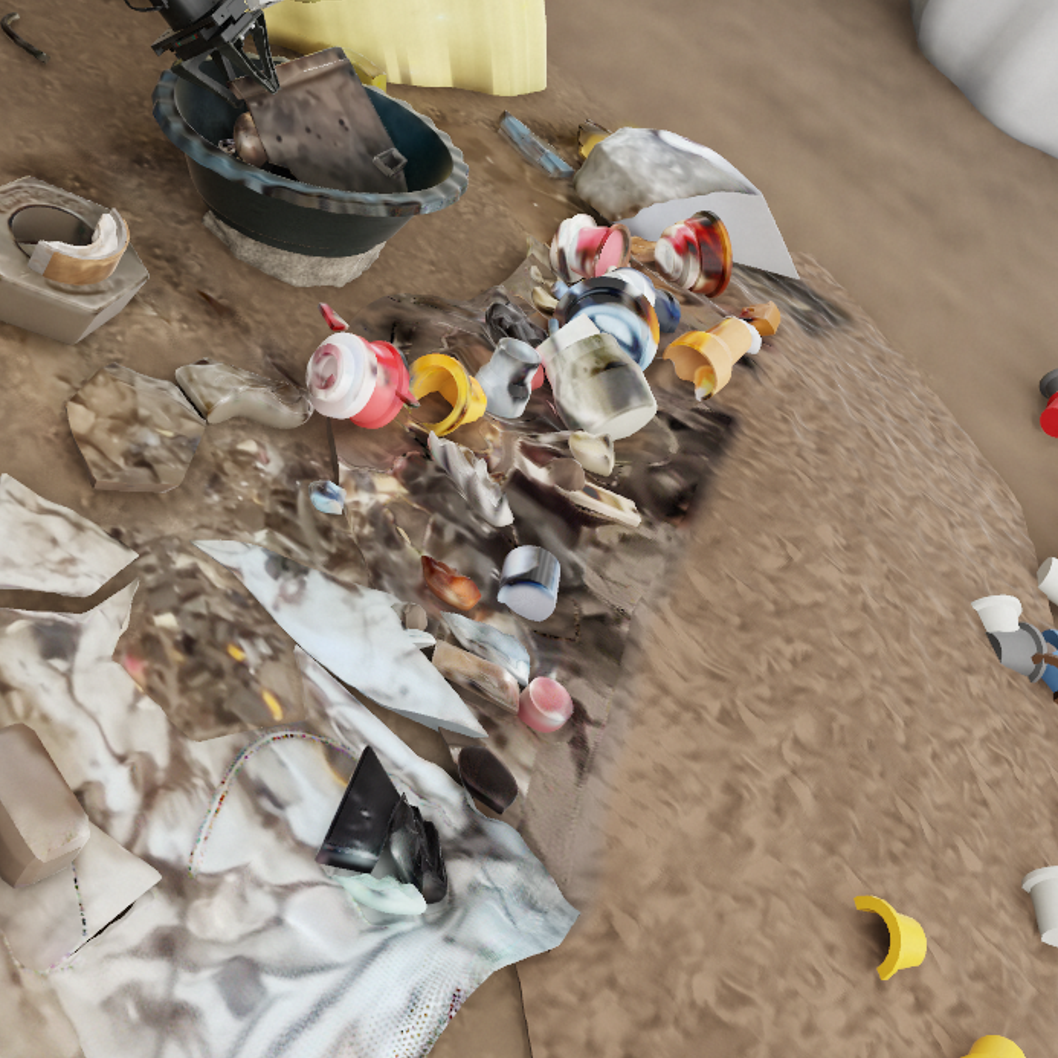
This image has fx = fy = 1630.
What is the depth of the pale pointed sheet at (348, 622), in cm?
132.1
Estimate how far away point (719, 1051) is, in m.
1.181
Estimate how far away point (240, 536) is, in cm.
133.6
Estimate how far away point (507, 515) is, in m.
1.446
